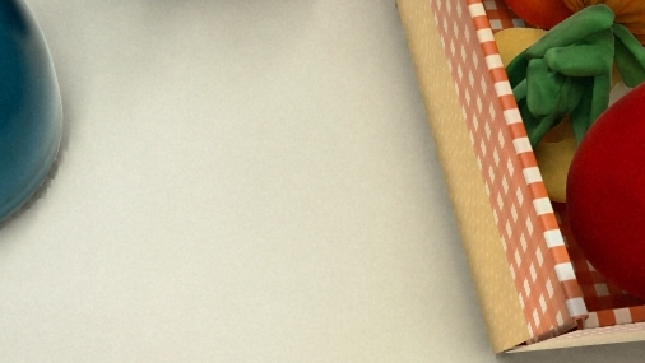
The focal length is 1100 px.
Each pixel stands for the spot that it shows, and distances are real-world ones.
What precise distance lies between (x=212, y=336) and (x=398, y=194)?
3.97 inches

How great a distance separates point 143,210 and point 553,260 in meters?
0.166

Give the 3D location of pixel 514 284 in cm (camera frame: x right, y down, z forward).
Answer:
(6.3, 3.4, 37.4)

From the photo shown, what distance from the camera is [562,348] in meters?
0.431

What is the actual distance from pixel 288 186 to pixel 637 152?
0.473 ft

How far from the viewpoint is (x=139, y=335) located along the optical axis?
15.57 inches

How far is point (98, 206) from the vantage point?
1.373 ft

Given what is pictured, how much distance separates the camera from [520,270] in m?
0.363

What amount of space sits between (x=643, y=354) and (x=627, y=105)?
120mm

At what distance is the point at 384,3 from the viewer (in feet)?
1.647

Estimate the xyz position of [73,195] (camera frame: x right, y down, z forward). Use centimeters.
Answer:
(-9.6, 0.5, 41.9)

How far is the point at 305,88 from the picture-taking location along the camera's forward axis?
46.9 cm

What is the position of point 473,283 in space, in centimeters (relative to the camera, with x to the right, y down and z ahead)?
(5.8, 4.0, 43.6)

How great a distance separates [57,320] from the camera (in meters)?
0.391

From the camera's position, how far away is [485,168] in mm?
387

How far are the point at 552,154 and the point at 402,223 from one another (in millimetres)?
63

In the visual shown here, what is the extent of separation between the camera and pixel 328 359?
0.407 meters
